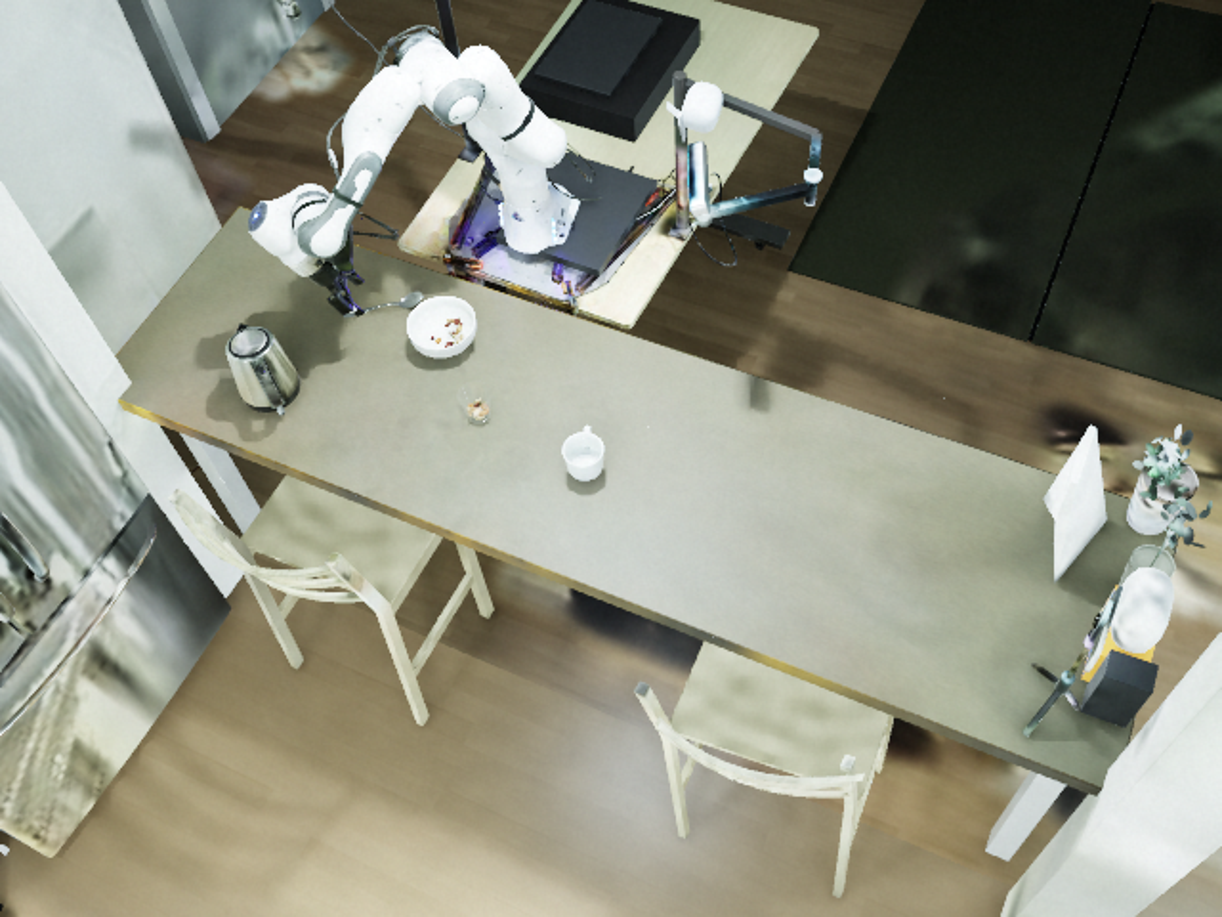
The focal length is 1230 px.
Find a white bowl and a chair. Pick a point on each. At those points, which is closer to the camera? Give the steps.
White bowl: pixel (424, 321), depth ≈ 293.2 cm
Chair: pixel (778, 726), depth ≈ 265.7 cm
Depths: 265.7 < 293.2
Closer to the camera: chair
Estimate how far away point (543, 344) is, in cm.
290.6
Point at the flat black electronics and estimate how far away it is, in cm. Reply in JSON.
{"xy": [604, 35], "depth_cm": 343.8}
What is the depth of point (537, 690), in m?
3.403
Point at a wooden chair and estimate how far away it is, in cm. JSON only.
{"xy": [359, 537], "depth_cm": 299.2}
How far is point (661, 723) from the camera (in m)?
2.362
